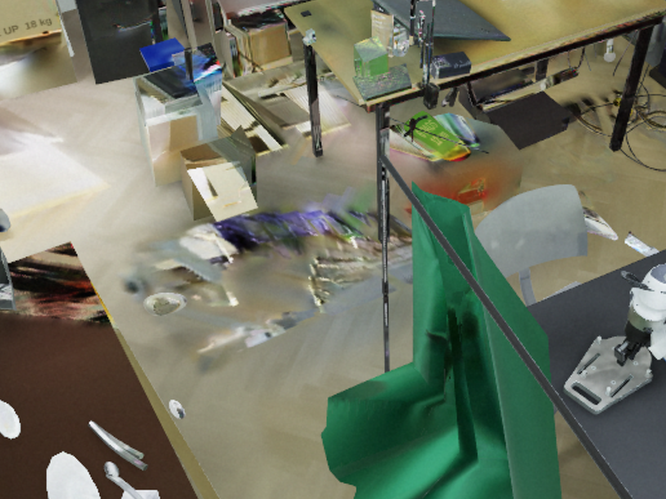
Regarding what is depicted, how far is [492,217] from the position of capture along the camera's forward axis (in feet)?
8.657

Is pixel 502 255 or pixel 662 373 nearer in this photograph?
pixel 662 373

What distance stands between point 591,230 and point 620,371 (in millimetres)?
696

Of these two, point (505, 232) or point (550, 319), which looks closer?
point (550, 319)

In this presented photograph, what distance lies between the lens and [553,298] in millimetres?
2453

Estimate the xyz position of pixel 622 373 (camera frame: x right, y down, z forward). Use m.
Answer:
(0.815, 0.347, 2.222)

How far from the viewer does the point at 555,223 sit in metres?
2.760

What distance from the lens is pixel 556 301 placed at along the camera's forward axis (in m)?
2.445

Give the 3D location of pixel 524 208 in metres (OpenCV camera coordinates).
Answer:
(0.651, -0.139, 2.698)

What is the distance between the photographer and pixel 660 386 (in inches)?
87.06

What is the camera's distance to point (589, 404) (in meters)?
2.160

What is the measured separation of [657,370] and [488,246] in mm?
674

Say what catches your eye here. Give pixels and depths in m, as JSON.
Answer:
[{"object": "grey chair", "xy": [533, 240], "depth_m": 2.759}]

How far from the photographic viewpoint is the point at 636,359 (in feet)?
7.386

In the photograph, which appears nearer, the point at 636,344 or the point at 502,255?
the point at 636,344

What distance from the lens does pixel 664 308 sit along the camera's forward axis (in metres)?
1.928

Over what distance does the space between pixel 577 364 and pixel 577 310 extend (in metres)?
0.203

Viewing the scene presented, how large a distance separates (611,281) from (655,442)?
0.568 m
